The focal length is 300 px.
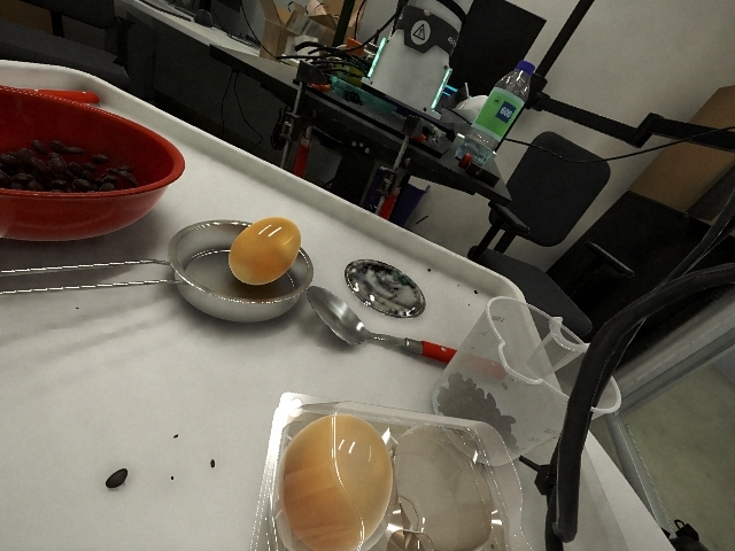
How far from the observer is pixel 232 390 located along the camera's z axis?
0.558 ft

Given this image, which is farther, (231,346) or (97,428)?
(231,346)

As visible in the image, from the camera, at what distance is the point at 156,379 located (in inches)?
6.27

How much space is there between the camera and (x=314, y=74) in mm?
499

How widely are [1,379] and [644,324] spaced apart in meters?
1.90

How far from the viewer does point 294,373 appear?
194 mm

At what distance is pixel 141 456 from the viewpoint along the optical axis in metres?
0.13

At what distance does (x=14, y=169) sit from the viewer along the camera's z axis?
21.3 centimetres

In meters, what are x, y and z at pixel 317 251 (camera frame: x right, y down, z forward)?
(-0.053, -0.025, 0.321)

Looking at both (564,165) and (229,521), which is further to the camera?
(564,165)

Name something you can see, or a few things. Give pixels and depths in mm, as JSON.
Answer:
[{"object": "water bottle", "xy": [490, 116], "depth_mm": 557}, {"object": "spoon", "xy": [345, 325], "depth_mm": 243}, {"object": "egg", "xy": [260, 263], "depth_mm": 218}, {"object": "small steel pan", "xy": [209, 249], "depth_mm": 250}]

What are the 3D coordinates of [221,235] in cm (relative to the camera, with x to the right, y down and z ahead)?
(-12.3, -3.3, 25.1)

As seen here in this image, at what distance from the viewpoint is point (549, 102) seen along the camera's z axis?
72.9cm

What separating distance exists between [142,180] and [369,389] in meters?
0.26

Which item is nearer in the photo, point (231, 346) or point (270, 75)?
point (231, 346)

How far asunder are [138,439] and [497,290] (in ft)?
1.25

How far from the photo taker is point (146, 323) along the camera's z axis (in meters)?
0.18

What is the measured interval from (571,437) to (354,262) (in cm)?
25.9
